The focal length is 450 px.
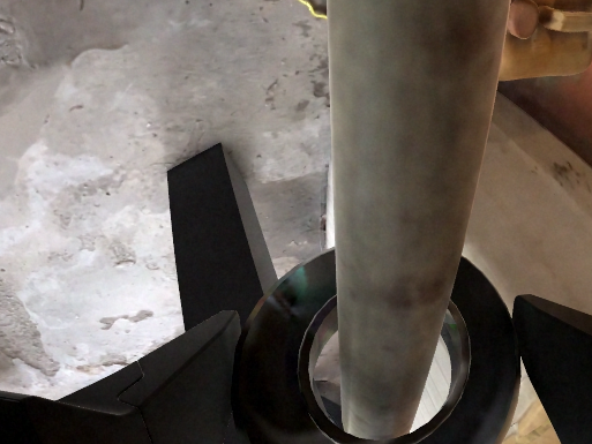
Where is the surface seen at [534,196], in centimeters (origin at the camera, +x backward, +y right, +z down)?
(-65.8, 38.2, -4.1)

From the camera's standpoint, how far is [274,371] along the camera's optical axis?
97 mm

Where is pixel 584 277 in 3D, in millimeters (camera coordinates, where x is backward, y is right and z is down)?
(-524, 388, 76)

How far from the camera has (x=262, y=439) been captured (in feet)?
0.288

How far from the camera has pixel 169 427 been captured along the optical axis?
0.069 m

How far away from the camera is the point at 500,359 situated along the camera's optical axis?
95 millimetres

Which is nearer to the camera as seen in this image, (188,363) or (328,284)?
(188,363)

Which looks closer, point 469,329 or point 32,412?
point 32,412

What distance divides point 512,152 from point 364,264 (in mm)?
792

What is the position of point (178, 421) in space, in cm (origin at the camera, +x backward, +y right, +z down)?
(-7.2, -2.1, 3.4)

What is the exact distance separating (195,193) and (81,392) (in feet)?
2.811

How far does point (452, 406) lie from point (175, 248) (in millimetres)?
772

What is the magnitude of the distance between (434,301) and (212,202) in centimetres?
81.4

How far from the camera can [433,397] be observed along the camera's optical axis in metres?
0.631

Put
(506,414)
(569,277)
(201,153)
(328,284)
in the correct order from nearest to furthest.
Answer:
(506,414)
(328,284)
(569,277)
(201,153)

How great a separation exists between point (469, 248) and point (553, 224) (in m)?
0.160

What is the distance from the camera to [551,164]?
710 millimetres

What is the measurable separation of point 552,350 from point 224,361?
71mm

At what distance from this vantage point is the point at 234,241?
76.7 centimetres

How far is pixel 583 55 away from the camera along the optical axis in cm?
62.2

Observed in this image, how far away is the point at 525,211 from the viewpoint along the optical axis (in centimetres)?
63.3

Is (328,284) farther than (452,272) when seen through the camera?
Yes

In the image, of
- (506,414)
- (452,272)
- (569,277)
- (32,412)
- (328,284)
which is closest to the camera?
(32,412)
